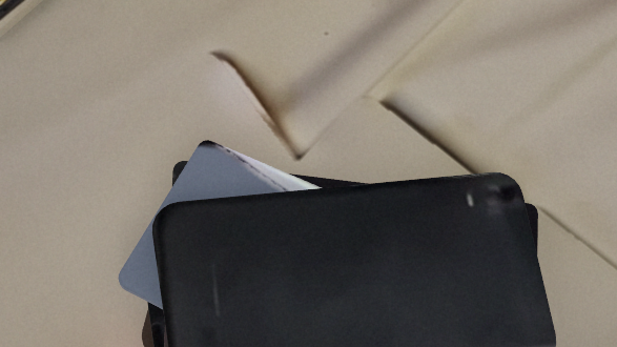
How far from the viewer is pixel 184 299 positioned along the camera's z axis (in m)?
0.431

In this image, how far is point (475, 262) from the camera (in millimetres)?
442

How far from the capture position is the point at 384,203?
44.6 centimetres

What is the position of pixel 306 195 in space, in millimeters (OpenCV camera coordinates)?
(-1, 8, 445)

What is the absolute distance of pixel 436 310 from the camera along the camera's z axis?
43.5cm

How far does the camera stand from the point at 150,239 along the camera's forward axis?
0.447 m

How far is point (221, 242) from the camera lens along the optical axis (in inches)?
17.24

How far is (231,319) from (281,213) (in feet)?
0.134

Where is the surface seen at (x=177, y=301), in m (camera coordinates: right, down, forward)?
(-0.044, 0.043, 0.431)

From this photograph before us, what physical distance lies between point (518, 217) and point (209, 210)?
0.109 m

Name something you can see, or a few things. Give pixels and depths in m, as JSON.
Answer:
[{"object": "black rounded rectangular slab", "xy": [361, 282], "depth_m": 0.437}]

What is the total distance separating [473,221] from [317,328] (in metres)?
0.067

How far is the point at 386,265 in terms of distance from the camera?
0.439m

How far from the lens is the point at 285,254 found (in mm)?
438
